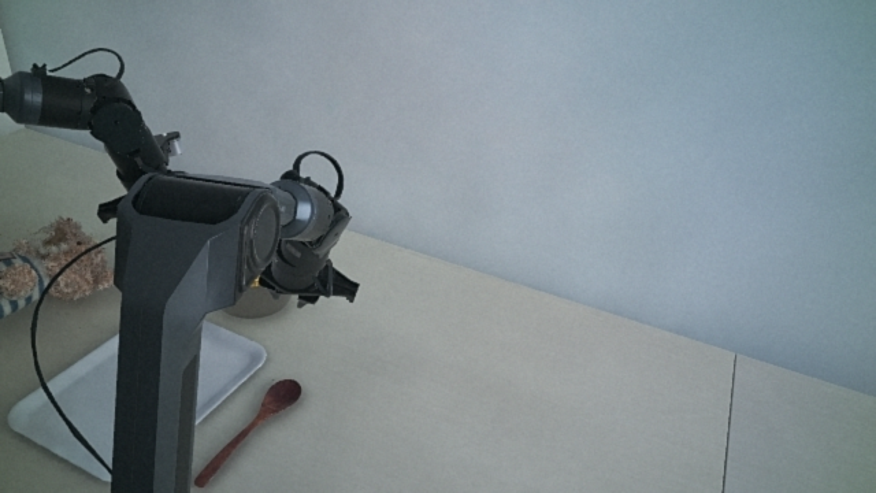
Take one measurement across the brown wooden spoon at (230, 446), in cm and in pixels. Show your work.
Actual size: about 18.0 cm
Edge pixels: (194, 483), (296, 380)
Size in the image = sqrt((296 - 194)^2 + (483 - 380)^2) = 145 px
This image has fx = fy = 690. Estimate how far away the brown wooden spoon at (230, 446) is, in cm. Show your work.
Distance from the camera = focal length * actual size / size in the image = 690 * 18.0 / 145 = 85.7 cm
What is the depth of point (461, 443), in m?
0.86
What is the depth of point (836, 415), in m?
0.96
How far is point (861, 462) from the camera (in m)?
0.90
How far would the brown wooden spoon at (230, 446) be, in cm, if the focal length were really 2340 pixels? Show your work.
Distance from the camera = focal length * actual size / size in the image = 2340 * 18.0 / 145 = 290.5 cm
